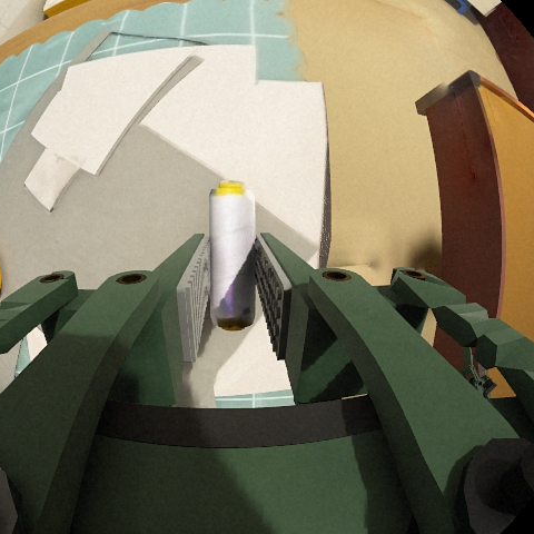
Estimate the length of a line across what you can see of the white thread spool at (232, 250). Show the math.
True span ≈ 6.9 cm
Endpoints: (232, 180), (232, 331)
Span in pixels = 331 - 180 = 151 px
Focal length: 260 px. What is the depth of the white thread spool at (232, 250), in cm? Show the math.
Depth = focal length * true span / span in pixels = 260 * 6.9 / 151 = 11.9 cm
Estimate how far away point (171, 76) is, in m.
0.164
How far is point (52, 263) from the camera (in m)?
0.176
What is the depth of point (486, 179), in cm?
61.0
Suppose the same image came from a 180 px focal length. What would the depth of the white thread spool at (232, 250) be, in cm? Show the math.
Depth = focal length * true span / span in pixels = 180 * 6.9 / 151 = 8.2 cm
